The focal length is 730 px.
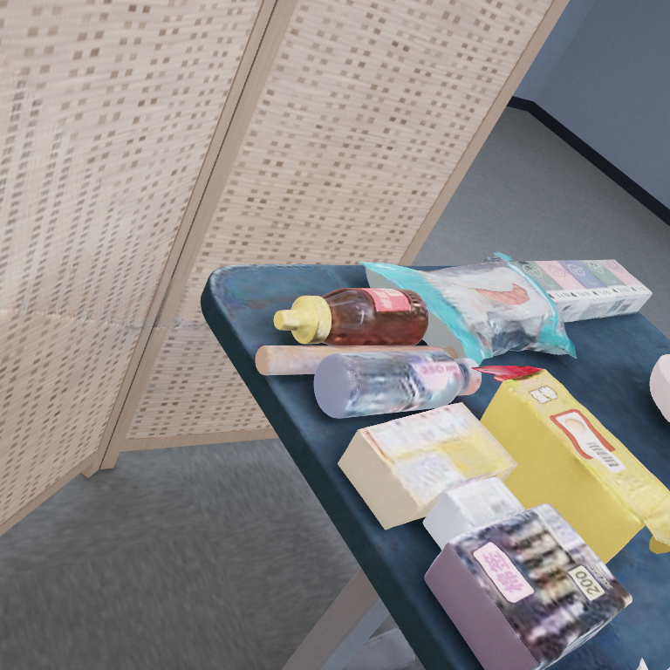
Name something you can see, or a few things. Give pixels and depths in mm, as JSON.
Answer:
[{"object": "clear plastic bottle", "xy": [433, 379], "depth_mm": 627}, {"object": "dark sauce bottle", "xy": [362, 321], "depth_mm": 649}, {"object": "dark package", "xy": [523, 601], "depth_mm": 475}]

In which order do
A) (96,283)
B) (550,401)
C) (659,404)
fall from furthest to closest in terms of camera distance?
(96,283) > (659,404) > (550,401)

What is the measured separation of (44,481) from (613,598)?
1.007 meters

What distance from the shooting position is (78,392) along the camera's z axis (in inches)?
44.88

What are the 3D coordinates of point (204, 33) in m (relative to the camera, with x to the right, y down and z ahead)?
(-0.150, -0.346, 0.841)

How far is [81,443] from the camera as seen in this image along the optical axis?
128.9cm

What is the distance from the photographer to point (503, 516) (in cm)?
54.2

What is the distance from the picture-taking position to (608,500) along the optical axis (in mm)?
551

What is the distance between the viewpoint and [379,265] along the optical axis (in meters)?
0.782

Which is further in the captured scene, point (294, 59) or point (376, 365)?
point (294, 59)

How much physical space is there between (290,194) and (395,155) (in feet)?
0.632

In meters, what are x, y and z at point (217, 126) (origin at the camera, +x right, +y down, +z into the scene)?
(-0.161, -0.286, 1.007)

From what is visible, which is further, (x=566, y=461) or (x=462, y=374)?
(x=462, y=374)

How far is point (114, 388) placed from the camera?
4.168ft

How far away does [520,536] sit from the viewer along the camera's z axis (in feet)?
1.716

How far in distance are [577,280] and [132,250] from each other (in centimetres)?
60.1

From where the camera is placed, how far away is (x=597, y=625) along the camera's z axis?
1.613 feet
